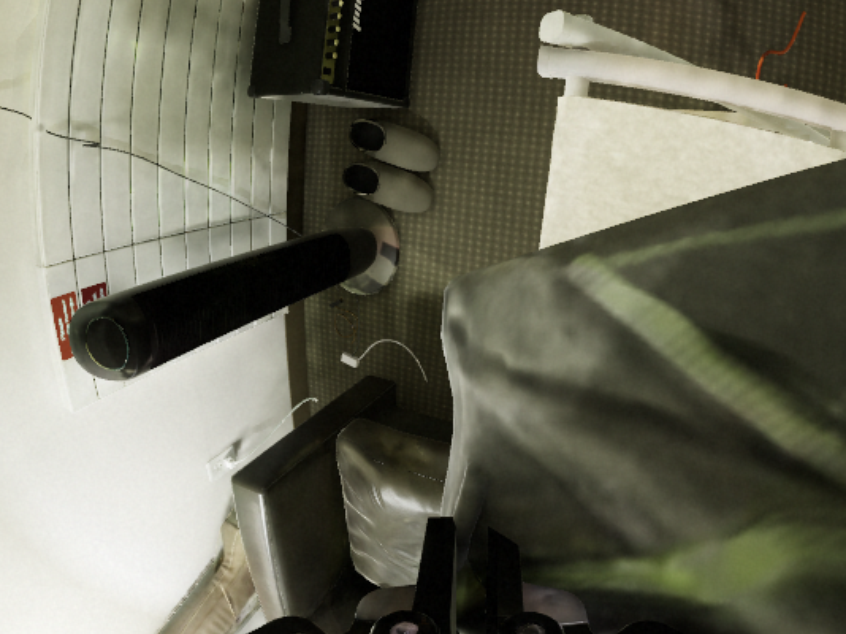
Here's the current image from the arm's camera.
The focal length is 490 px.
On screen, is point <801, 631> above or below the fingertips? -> below
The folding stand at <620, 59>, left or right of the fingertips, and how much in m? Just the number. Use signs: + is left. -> -0.058
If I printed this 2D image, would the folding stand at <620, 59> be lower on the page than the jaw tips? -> no
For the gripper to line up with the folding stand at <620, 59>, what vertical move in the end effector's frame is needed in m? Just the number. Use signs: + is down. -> -0.152
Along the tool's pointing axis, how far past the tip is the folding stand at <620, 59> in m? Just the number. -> 0.080
